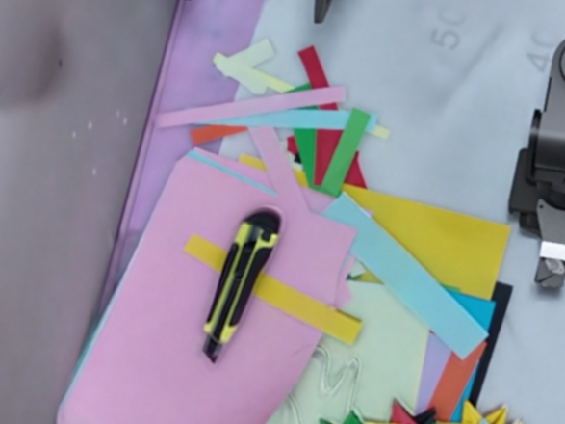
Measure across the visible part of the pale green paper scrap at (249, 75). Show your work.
Real span ≈ 4.9 cm
Opposite edges: (242, 51), (255, 93)
Span in the image = √((255 − 242)² + (93 − 51)²) = 44 px
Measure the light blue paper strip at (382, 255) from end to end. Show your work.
Real span ≈ 21.1 cm
Opposite edges: (330, 205), (476, 346)
Span in the image = √((476 − 330)² + (346 − 205)²) = 203 px
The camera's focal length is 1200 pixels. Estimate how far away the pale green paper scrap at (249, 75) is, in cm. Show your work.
Depth = focal length × real span ÷ span in the image = 1200 × 4.9 ÷ 44 = 133.6 cm
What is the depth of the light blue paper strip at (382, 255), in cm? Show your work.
Depth = focal length × real span ÷ span in the image = 1200 × 21.1 ÷ 203 = 124.7 cm
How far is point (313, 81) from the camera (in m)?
1.269
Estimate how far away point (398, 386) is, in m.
1.225
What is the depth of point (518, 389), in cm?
121.3
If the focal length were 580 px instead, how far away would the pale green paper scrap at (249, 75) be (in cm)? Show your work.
Depth = focal length × real span ÷ span in the image = 580 × 4.9 ÷ 44 = 64.6 cm
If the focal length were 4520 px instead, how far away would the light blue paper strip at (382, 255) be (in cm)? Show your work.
Depth = focal length × real span ÷ span in the image = 4520 × 21.1 ÷ 203 = 469.8 cm
